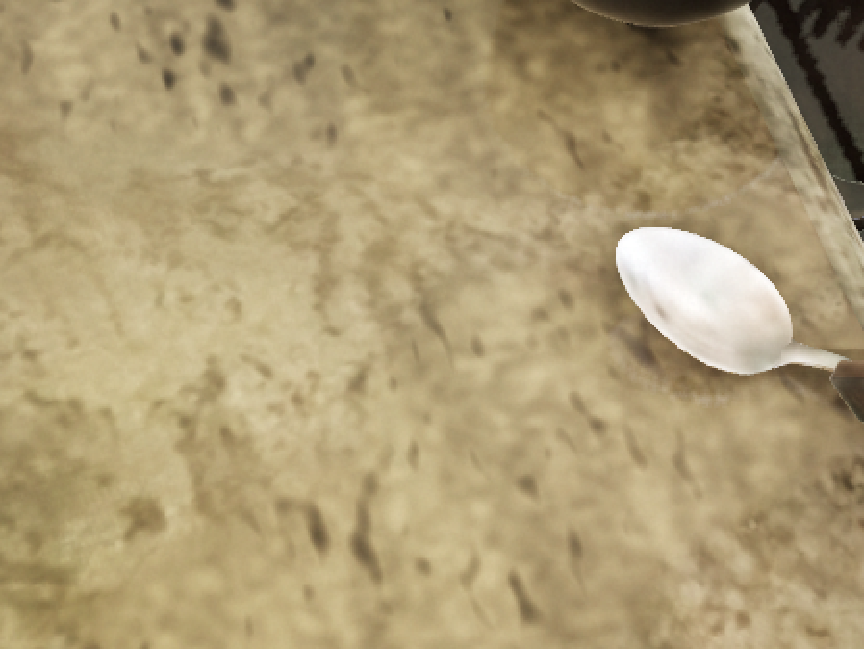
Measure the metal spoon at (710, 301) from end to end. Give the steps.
Physical size ~ 6.0 cm
Edge pixels: (628, 233), (784, 363)
Apparent size = sqrt((784 - 628)**2 + (363 - 233)**2) = 203 px
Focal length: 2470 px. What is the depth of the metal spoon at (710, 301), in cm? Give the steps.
Depth = focal length * physical size / apparent size = 2470 * 6.0 / 203 = 73.0 cm
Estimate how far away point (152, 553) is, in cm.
71.2
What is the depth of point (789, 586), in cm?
69.5
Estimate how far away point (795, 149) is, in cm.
78.7
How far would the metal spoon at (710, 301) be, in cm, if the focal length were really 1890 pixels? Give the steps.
Depth = focal length * physical size / apparent size = 1890 * 6.0 / 203 = 55.9 cm
